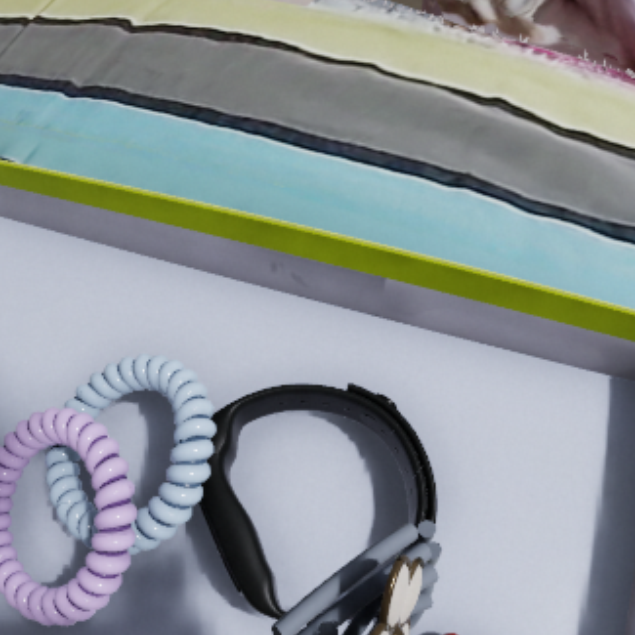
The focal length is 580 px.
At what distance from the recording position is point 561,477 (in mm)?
147

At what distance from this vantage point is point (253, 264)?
17.0 centimetres

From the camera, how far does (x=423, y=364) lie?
0.542ft

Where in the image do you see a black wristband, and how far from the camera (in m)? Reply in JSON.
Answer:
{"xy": [258, 591], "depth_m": 0.118}

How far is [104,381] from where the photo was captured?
0.479 feet

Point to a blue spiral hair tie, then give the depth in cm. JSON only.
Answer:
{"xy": [155, 374], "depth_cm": 14.0}

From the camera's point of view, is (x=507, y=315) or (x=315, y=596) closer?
(x=315, y=596)

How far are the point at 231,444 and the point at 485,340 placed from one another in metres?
0.08

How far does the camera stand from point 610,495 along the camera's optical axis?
0.473 ft

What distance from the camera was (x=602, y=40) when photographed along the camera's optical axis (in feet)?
1.07

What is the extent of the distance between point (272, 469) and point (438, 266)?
0.07 metres

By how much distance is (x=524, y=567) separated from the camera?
13.5 centimetres

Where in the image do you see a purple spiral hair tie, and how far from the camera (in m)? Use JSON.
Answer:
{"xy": [42, 426], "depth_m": 0.132}

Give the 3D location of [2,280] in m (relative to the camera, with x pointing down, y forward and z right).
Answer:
(-0.012, 0.179, -0.108)

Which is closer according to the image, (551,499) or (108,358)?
(551,499)

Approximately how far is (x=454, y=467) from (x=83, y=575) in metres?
0.10

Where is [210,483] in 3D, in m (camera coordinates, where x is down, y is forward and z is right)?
(0.039, 0.130, -0.025)

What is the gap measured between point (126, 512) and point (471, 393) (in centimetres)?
9.8

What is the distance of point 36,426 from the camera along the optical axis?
132 mm
